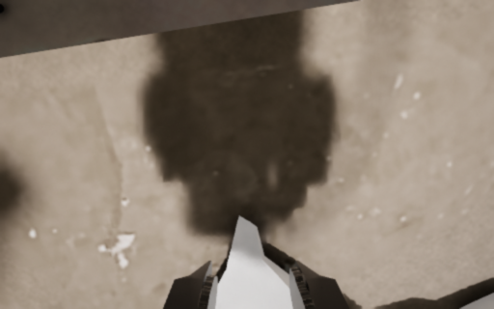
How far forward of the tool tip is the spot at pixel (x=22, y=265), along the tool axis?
3.8 cm.
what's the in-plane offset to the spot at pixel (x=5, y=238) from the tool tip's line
13.8 cm left and 0.0 cm up.
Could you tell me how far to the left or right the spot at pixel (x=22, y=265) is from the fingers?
13.1 cm left.
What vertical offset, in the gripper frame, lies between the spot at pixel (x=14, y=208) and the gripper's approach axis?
1.8 cm up.
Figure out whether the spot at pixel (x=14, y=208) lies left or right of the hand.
Left.
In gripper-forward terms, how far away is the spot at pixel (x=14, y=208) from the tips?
3.4 cm.
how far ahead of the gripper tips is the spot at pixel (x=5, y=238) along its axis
3.7 cm.
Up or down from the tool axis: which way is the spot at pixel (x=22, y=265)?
Down.
